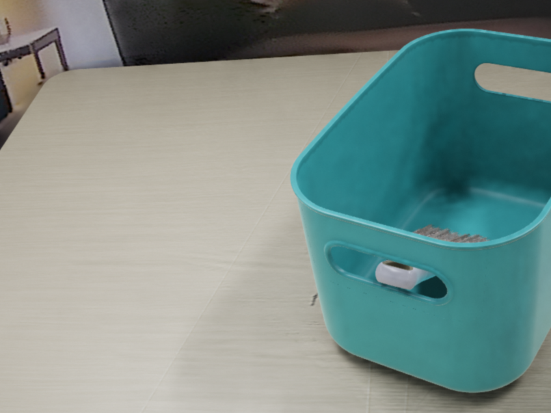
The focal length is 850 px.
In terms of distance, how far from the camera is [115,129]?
905mm

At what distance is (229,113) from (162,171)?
4.44 inches

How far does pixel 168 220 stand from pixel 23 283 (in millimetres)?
134

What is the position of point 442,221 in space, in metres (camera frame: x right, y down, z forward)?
(0.139, 0.012, 0.708)

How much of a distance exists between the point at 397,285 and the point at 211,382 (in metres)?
0.17

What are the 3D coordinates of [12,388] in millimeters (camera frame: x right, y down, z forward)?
(-193, 133, 631)

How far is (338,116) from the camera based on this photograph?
0.59 m

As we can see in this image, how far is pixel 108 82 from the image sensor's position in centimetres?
99.2

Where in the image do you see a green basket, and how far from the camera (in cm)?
[470,180], 73.5 cm

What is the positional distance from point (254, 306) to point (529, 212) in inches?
9.48

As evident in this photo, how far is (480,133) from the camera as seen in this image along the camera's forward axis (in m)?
0.71

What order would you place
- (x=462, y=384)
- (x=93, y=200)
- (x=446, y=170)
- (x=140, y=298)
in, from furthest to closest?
(x=93, y=200) → (x=446, y=170) → (x=140, y=298) → (x=462, y=384)

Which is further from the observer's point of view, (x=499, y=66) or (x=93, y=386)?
(x=499, y=66)

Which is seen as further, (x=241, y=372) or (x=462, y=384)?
(x=241, y=372)

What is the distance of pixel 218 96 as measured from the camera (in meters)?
0.93

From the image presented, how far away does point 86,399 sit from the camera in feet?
2.01

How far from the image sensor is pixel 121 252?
739 millimetres

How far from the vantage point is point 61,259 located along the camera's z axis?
0.74 metres
